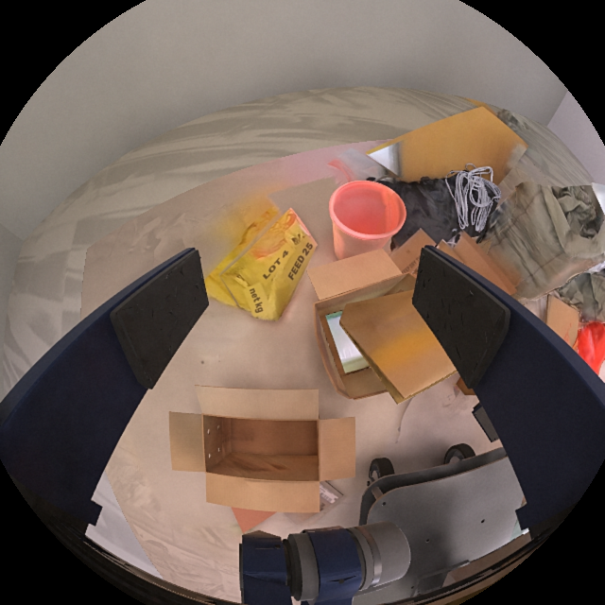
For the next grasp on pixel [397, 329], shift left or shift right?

Right

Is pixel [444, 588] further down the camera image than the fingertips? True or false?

True

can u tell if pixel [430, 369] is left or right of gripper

Right

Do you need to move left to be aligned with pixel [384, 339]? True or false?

False

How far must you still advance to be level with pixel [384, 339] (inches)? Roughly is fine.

10 inches

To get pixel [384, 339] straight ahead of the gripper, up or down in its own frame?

Down

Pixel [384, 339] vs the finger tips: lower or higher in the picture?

Lower

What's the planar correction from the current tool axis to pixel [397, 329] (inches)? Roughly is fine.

Right 7 inches / down 9 inches

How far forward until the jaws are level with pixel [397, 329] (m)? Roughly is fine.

0.28 metres

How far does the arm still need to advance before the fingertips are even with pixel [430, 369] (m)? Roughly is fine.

0.19 metres

